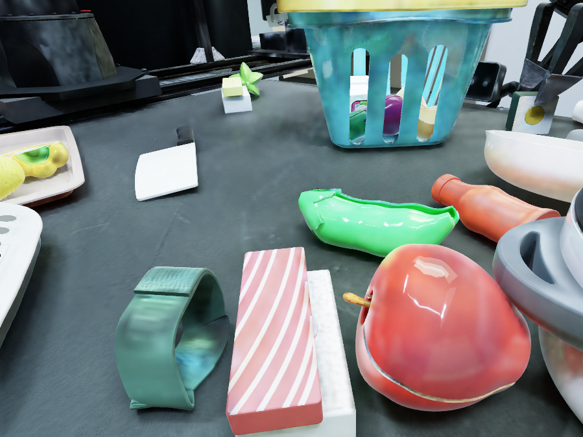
For a 8 centimetres opening, is the red toy food seen at <436, 305> narrow enough? Answer yes or no.
yes
Depth of the striped block seen at <278, 292> from the viewer?
about 13.3 centimetres
What's the actual width across the striped block seen at <278, 292>?
about 2.5 centimetres
the dark green toy seen at <198, 298>, width
about 4.5 centimetres
Which is nearest the camera out of the red toy food seen at <436, 305> and the toy cleaver?
the red toy food
